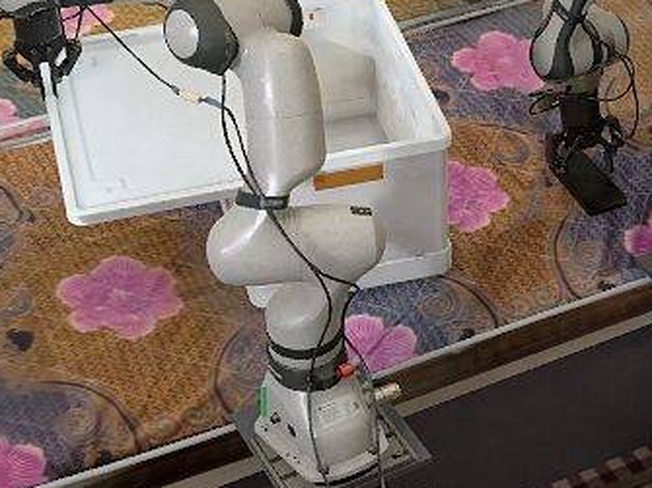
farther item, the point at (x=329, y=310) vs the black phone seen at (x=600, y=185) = The black phone seen at (x=600, y=185)
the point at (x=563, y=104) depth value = 305 cm
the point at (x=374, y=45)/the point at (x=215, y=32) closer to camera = The point at (x=215, y=32)
